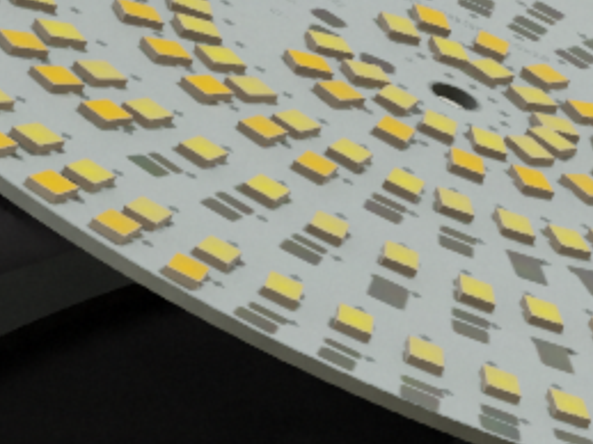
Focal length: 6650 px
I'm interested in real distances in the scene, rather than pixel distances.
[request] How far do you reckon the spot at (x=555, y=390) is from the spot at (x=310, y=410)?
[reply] approx. 0.074 m
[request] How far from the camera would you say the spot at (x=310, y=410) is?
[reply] approx. 0.569 m
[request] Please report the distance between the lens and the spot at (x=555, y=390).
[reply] approx. 0.497 m
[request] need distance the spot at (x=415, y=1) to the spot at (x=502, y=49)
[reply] approx. 0.009 m
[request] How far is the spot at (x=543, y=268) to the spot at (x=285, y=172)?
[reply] approx. 0.022 m
